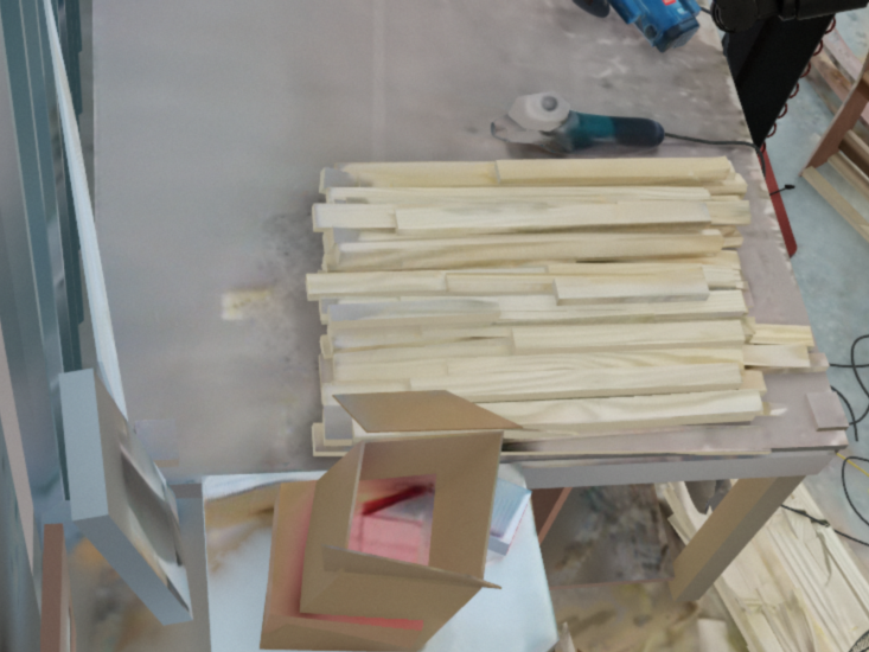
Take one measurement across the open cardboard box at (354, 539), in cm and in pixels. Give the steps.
Physical size ≈ 30.3 cm
Edges: (271, 538), (488, 542)
Apparent size = √((488 − 271)² + (542 − 538)²) = 217 px
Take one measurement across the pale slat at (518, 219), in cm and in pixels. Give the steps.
Physical size ≈ 56.4 cm
Edges: (395, 222), (710, 216)
Apparent size = √((710 − 395)² + (222 − 216)²) = 315 px
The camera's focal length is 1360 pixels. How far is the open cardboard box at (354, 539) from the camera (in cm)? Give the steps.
Depth = focal length × physical size / apparent size = 1360 × 30.3 / 217 = 189.9 cm
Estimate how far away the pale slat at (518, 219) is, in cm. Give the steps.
Depth = focal length × physical size / apparent size = 1360 × 56.4 / 315 = 243.5 cm
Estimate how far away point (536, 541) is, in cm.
210.1
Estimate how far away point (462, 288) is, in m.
2.256
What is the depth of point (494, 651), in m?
1.991
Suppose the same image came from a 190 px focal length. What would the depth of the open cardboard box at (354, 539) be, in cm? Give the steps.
Depth = focal length × physical size / apparent size = 190 × 30.3 / 217 = 26.5 cm
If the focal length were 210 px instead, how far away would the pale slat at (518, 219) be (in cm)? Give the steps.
Depth = focal length × physical size / apparent size = 210 × 56.4 / 315 = 37.6 cm
